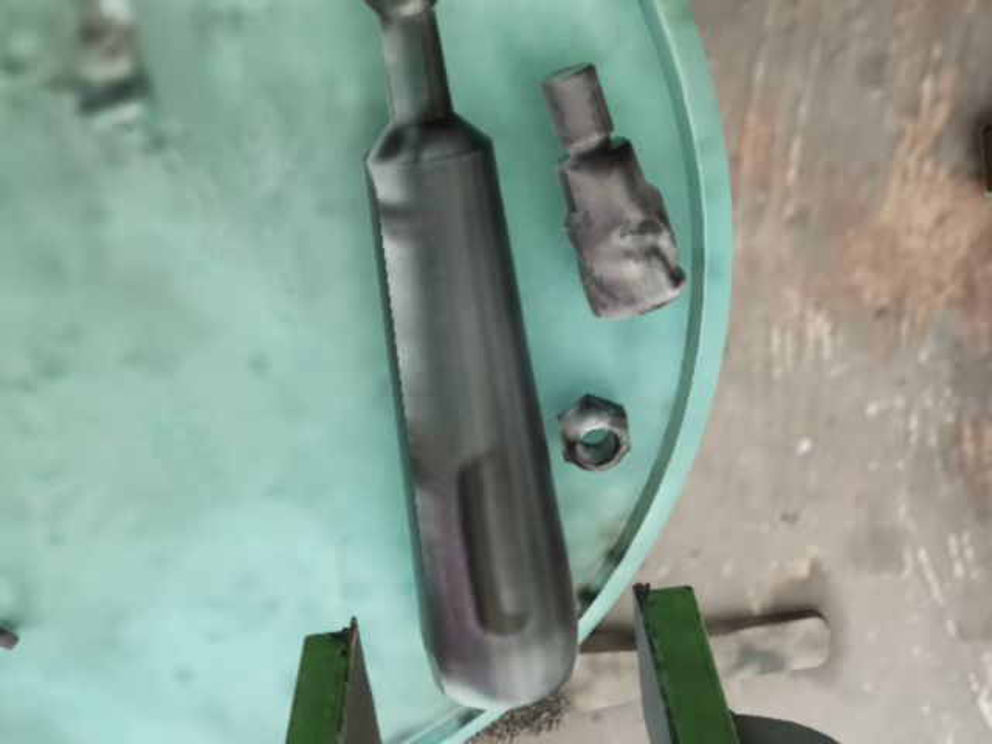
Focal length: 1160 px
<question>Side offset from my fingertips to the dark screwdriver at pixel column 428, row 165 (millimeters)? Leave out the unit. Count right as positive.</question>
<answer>-9</answer>
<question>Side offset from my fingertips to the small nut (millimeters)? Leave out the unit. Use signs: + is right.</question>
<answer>13</answer>
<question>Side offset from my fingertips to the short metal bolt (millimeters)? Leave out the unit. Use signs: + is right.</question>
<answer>13</answer>
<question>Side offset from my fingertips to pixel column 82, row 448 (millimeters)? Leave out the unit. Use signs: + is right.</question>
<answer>-61</answer>
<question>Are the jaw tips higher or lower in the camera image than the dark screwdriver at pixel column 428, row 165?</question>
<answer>lower</answer>
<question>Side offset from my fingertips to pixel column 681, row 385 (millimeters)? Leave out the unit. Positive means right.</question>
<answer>27</answer>
